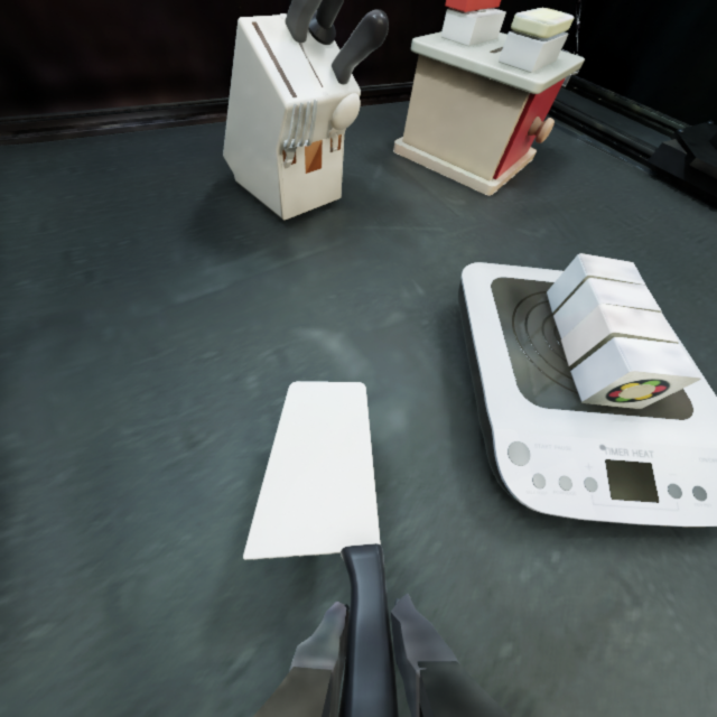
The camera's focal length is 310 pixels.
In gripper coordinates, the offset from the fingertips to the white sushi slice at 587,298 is 5.4 inches to the right, 4.2 inches up and 4.1 inches forward.
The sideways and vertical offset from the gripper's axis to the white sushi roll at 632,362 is 5.3 inches to the right and 2.9 inches up.
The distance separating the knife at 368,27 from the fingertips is 12.3 inches.
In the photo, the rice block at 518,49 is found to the right of the gripper.
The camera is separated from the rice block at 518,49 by 11.6 inches.
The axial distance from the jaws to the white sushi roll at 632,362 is 2.5 inches.
